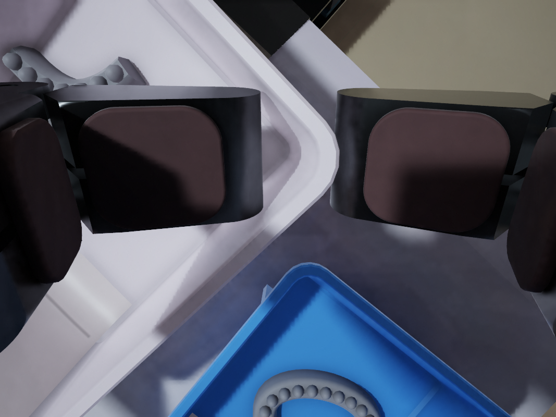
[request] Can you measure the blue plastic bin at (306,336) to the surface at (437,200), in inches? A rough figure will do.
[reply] about 6 in
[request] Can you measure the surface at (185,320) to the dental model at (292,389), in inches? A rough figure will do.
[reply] about 6 in
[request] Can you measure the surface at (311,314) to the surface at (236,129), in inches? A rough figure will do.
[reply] about 7 in
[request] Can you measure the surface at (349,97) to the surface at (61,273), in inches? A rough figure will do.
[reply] about 3 in
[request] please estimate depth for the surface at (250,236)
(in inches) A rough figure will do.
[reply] about 4 in
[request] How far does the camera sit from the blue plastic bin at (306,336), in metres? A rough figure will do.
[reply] about 0.23 m
